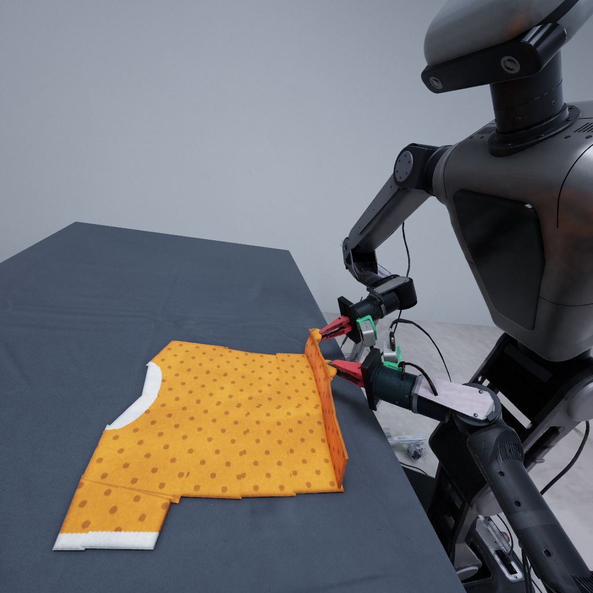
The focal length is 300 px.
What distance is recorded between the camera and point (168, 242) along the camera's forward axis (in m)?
1.200

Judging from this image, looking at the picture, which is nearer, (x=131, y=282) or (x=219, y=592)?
(x=219, y=592)

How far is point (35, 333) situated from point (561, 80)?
917 mm

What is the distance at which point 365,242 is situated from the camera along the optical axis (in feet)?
2.813

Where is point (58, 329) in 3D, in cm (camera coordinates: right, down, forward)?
(-49.6, 6.8, 62.2)

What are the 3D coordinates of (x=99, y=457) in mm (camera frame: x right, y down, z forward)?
(-268, 219, 405)

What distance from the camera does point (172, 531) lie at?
352 millimetres

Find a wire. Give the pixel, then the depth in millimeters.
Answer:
[550, 484], 660 millimeters

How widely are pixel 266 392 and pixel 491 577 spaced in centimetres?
94.6

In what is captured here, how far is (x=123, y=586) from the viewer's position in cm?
30.3

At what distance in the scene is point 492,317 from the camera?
602mm

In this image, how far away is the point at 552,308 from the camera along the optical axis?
0.424m

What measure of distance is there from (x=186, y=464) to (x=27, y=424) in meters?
0.240

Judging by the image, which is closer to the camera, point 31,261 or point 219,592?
point 219,592

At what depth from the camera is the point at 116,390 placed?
20.27 inches

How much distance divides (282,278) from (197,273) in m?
0.301

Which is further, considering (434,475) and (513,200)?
(434,475)

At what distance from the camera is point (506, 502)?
1.126 ft
